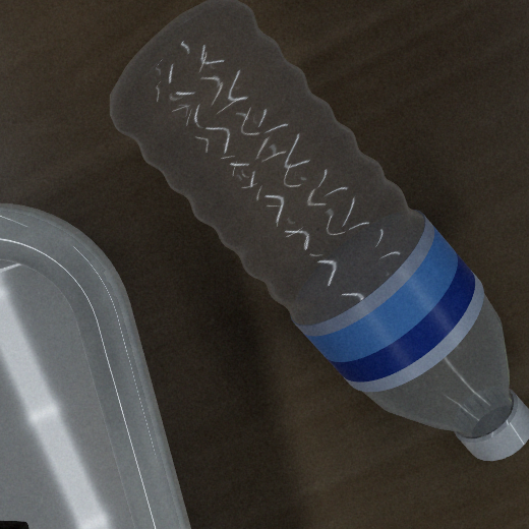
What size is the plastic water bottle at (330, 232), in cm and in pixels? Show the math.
Physical span ≈ 18.0 cm
Edges: (154, 36), (501, 423)
Apparent span = √((501 - 154)² + (423 - 36)²) = 520 px
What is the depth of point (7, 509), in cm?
27.3
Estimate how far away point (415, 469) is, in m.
0.282
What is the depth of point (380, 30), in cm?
25.6
